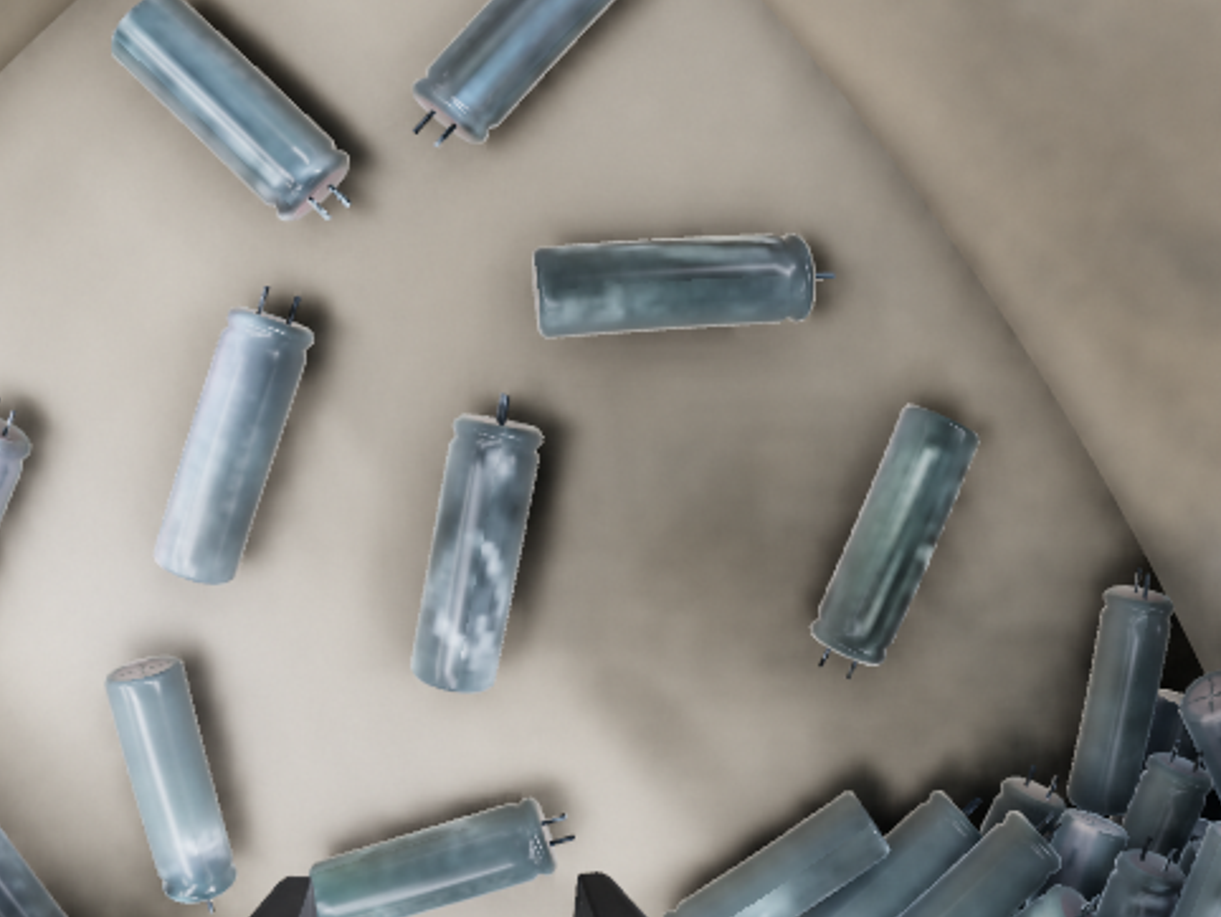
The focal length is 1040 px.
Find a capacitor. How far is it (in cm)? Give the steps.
Position in the image: (490, 477)
Endpoints: (447, 691), (505, 393)
Apparent size = sqrt((505 - 447)^2 + (691 - 393)^2) = 304 px
True size ≈ 4.5 cm
Depth = focal length * true size / apparent size = 1040 * 4.5 / 304 = 15.4 cm
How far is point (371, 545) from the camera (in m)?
0.163
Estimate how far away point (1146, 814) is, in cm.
15.5
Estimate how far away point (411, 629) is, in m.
0.167
